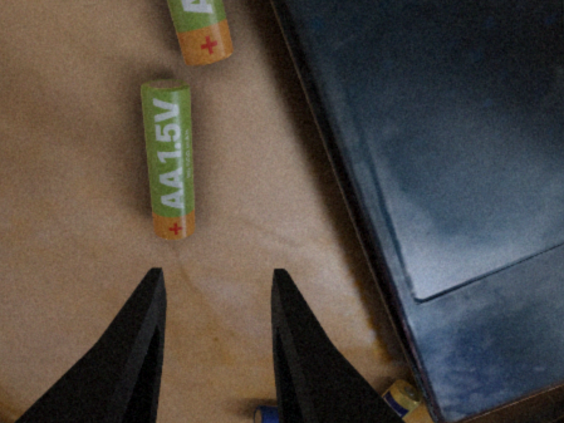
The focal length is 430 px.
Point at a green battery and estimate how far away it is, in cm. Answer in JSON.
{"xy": [163, 96], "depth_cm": 12.1}
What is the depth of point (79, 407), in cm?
6.9
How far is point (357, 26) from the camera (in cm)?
11.8
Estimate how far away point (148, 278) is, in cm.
10.9
